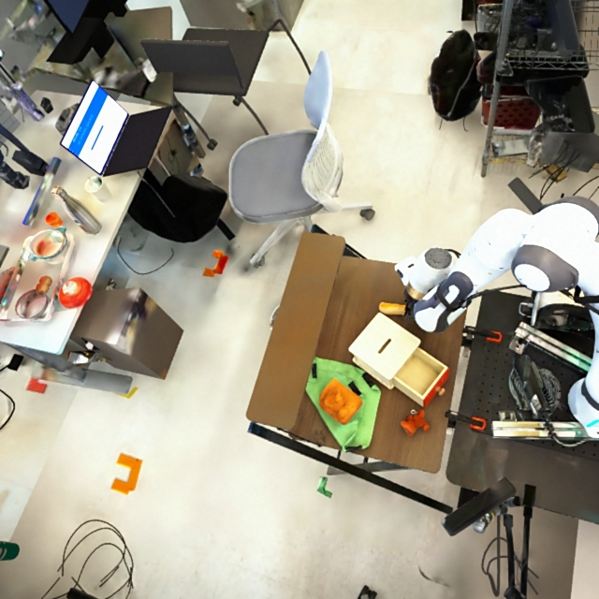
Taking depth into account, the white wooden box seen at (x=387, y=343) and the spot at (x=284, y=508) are 3.1 ft apart.
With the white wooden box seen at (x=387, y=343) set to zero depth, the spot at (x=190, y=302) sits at 3.4 ft.
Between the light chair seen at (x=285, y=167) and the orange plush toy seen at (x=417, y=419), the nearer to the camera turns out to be the orange plush toy.
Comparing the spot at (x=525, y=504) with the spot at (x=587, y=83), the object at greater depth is the spot at (x=587, y=83).
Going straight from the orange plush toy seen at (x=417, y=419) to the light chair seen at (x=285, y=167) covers 4.3 ft.
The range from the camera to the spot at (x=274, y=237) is 8.7 ft.
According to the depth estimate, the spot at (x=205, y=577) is 7.2 ft from the camera.
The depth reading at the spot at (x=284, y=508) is 7.4 ft.
